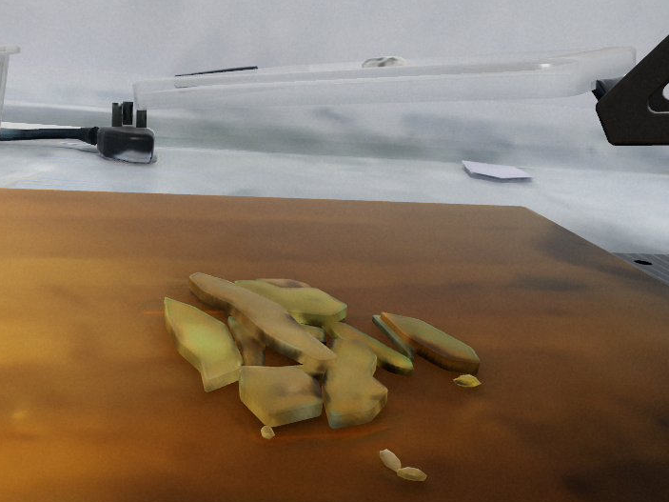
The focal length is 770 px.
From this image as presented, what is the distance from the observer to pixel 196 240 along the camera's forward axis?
0.275m

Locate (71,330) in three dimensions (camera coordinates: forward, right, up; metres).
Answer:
(0.195, -0.067, -0.020)

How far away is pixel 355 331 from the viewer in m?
0.207

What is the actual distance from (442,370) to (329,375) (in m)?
0.033

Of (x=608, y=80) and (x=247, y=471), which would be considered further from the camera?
(x=608, y=80)

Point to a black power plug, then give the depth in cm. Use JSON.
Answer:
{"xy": [110, 147], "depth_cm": 48.4}

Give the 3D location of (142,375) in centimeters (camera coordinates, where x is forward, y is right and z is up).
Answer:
(17.6, -4.4, -2.9)

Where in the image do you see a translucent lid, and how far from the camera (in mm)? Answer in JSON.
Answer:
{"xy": [410, 76], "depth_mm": 240}

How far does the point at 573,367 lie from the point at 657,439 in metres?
0.036

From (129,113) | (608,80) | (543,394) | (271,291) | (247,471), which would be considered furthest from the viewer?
(129,113)

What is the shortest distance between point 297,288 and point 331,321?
0.069 ft

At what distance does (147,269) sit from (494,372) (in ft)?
0.369

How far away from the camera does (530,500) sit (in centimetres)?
14.6

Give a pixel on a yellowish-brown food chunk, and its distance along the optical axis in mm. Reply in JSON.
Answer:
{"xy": [360, 393], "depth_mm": 171}

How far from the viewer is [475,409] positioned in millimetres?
178

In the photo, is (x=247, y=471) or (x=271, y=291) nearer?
(x=247, y=471)

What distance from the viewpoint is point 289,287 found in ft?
0.764

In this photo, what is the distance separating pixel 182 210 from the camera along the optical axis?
310 millimetres

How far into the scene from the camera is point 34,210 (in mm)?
290

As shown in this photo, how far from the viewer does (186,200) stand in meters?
0.326
